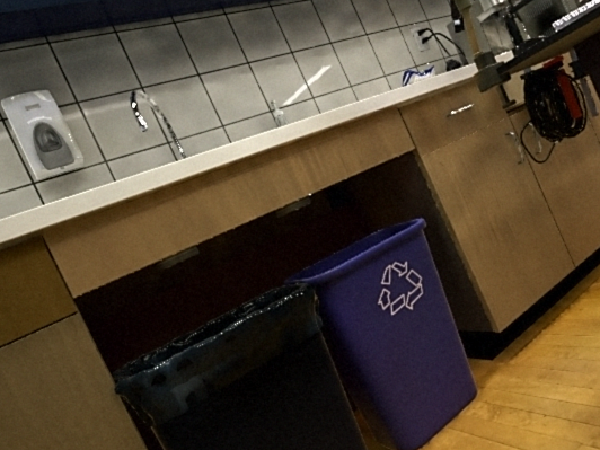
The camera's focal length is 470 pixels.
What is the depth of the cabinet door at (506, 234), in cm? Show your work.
True span ≈ 55.9 cm
Edges: (462, 137), (536, 300)
Span in the image = √((536 − 462)² + (300 − 137)²) = 179 px
Distance = focal length × true span ÷ span in the image = 470 × 55.9 ÷ 179 = 146.8 cm
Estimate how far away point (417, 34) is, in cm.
226.0
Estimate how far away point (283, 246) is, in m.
1.497
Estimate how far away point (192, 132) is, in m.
1.629
